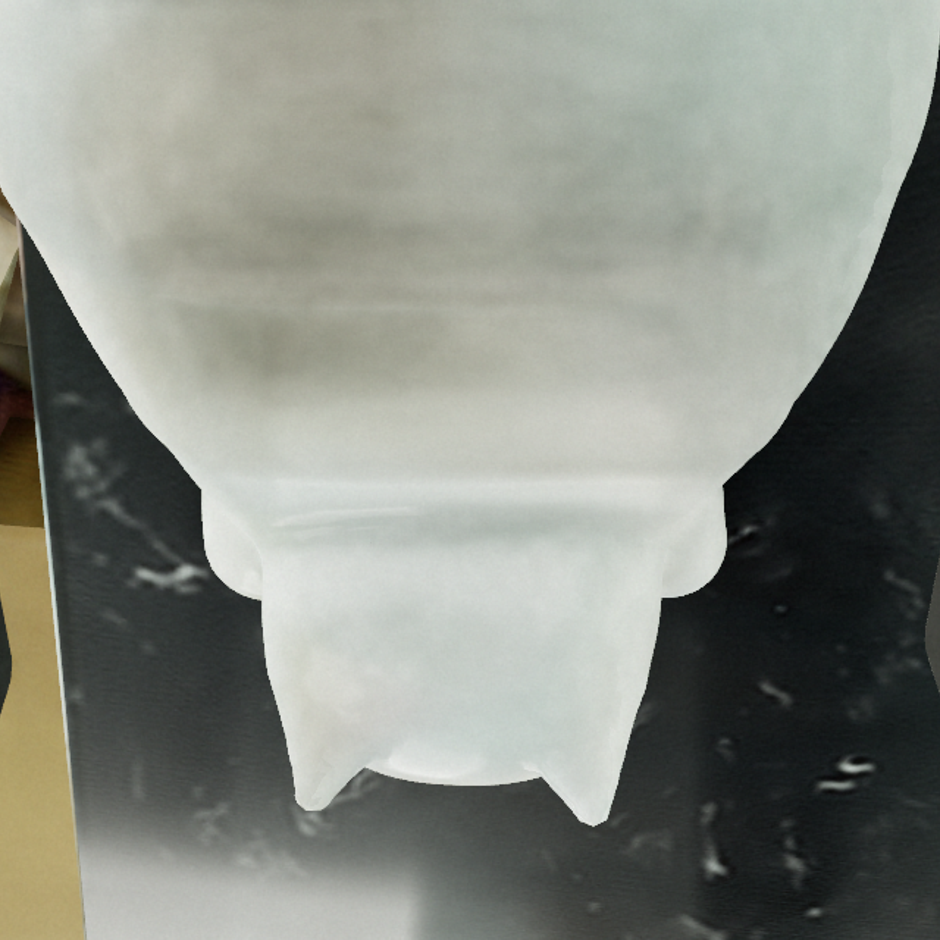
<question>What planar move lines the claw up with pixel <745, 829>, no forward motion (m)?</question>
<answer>right by 0.071 m; down by 0.151 m</answer>
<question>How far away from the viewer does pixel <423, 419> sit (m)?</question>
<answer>0.126 m</answer>
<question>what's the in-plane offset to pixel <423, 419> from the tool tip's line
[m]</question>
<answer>left by 0.004 m; up by 0.010 m</answer>
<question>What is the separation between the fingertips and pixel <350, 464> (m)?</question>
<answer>0.034 m</answer>
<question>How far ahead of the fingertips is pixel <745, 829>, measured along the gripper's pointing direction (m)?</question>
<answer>0.136 m</answer>
